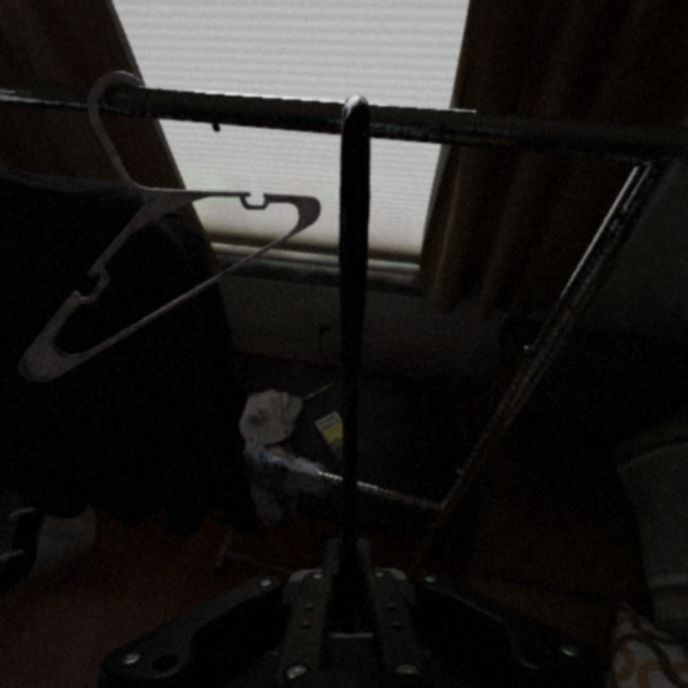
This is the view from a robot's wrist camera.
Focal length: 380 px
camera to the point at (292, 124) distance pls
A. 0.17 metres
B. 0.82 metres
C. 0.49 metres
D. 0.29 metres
D.
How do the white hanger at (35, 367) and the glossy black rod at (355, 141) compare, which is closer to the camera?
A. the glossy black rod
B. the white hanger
A.
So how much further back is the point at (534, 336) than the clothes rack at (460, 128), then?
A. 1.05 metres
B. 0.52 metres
A.
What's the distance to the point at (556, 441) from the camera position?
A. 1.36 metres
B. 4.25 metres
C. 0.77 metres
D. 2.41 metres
A.
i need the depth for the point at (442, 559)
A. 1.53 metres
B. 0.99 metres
A.
